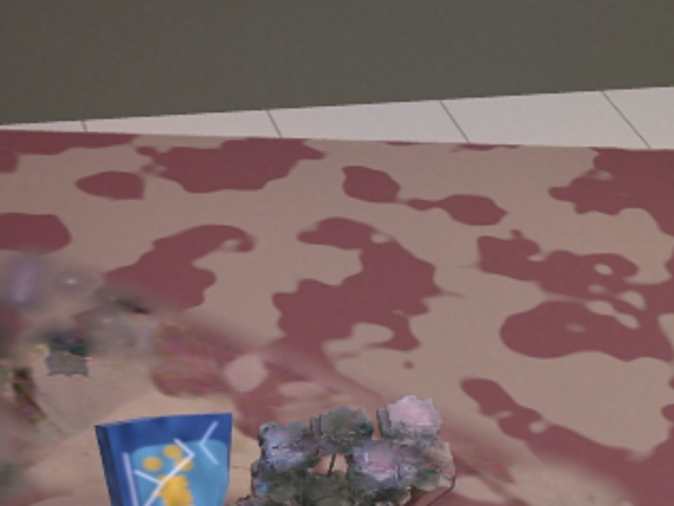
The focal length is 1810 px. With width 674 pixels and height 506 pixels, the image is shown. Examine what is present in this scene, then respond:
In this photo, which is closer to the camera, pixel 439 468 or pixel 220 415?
pixel 439 468

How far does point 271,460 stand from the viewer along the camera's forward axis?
1346mm

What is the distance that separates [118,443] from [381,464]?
0.211 m

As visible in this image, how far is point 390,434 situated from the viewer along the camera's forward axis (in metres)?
1.315

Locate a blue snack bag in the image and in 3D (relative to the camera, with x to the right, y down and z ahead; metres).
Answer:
(141,462), at (-0.150, 0.161, 1.397)

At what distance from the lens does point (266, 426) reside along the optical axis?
1370 mm

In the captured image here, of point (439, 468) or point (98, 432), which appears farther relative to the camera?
point (98, 432)

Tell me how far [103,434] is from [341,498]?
194 millimetres

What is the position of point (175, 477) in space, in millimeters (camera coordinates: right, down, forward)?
(-124, 173, 1404)

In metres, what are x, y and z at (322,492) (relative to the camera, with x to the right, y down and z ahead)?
(-0.011, 0.181, 1.368)

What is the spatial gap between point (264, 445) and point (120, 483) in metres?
0.123

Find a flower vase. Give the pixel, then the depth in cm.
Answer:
(271,477), 135.2 cm

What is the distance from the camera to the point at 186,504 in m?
1.402

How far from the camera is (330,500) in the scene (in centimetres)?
136.0

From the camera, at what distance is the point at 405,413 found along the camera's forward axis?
4.363ft

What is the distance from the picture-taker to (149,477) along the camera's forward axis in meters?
1.397

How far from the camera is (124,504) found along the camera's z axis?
138.9 centimetres

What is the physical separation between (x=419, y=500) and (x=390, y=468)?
3.260 feet
